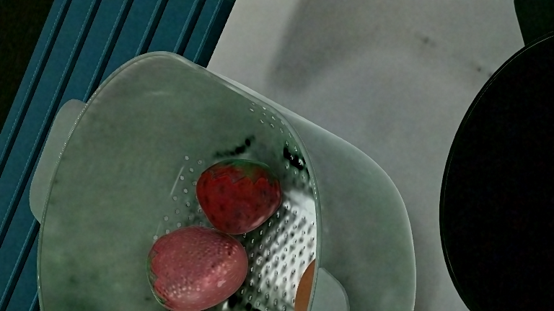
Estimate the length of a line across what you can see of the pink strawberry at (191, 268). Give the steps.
Actual size ≈ 5.7 cm
Edges: (149, 285), (244, 249)
Size in pixels = sqrt((244 - 149)^2 + (285 - 249)^2) = 102 px
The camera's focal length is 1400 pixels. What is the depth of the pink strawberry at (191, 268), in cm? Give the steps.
Depth = focal length * actual size / size in pixels = 1400 * 5.7 / 102 = 78.2 cm
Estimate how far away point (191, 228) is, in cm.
79.3
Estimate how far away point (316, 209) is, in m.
0.60
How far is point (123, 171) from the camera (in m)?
0.82
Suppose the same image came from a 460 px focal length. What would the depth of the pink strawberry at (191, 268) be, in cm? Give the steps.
Depth = focal length * actual size / size in pixels = 460 * 5.7 / 102 = 25.7 cm
